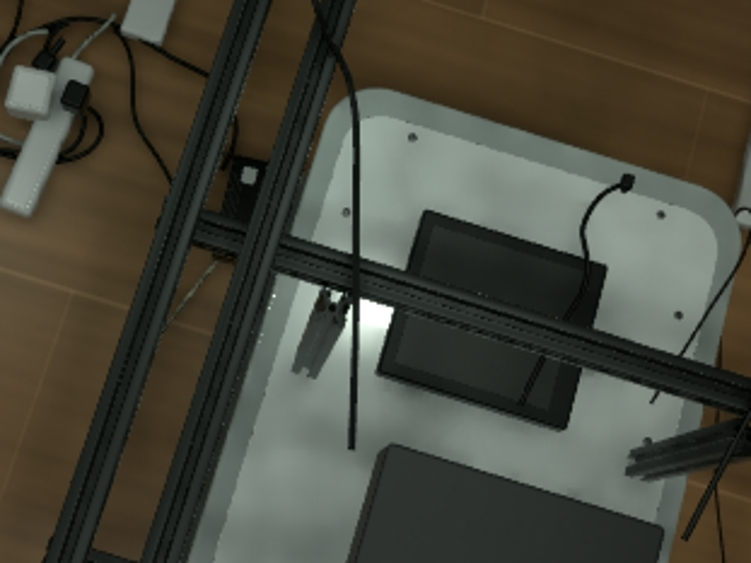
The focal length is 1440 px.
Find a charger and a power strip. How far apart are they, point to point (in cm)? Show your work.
Charger: at (35, 105), depth ≈ 209.6 cm
Power strip: at (51, 138), depth ≈ 212.0 cm
Gap across the image ≈ 5.1 cm
Depth gap = 212.0 - 209.6 = 2.4 cm
Straight-line distance = √(gap across the image² + depth gap²) = √(5.1² + 2.4²) = 5.6 cm
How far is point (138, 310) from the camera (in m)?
1.192
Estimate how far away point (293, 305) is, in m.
1.615
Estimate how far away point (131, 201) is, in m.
2.138
